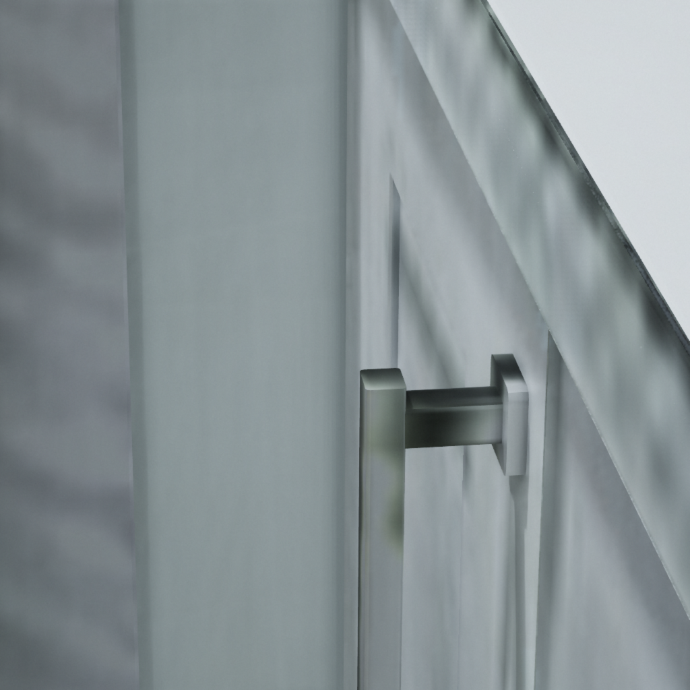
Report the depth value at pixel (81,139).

about 76.2 centimetres

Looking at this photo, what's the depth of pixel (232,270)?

about 80.5 centimetres

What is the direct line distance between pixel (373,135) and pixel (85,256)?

about 10.2 centimetres

